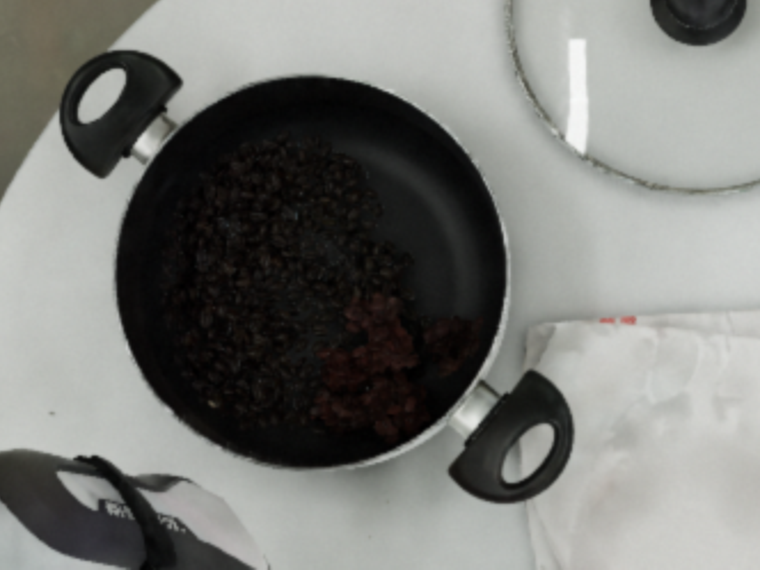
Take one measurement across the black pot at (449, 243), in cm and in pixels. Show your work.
Real span ≈ 25.4 cm
Edge pixels: (286, 469), (348, 75)
Apparent span = sqrt((348 - 286)^2 + (469 - 75)^2) = 399 px
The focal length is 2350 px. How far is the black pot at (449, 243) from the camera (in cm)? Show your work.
Distance = focal length * real span / apparent span = 2350 * 25.4 / 399 = 149.6 cm
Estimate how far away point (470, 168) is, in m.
1.468
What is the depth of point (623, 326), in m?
1.485
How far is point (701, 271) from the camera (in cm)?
149.8
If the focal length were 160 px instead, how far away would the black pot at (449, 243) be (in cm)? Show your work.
Distance = focal length * real span / apparent span = 160 * 25.4 / 399 = 10.2 cm
